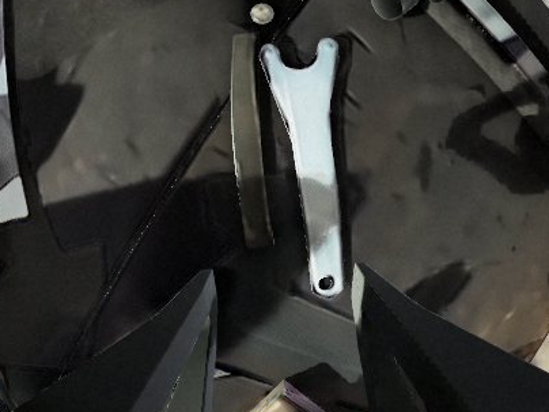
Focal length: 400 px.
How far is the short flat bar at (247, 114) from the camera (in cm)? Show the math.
True size ~ 11.5 cm
Edges: (242, 34), (257, 247)
Size in pixels = sqrt((257 - 242)**2 + (247 - 34)**2) = 214 px
Depth = focal length * true size / size in pixels = 400 * 11.5 / 214 = 21.5 cm
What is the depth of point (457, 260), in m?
0.208
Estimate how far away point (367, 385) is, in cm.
9.8
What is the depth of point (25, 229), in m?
0.207
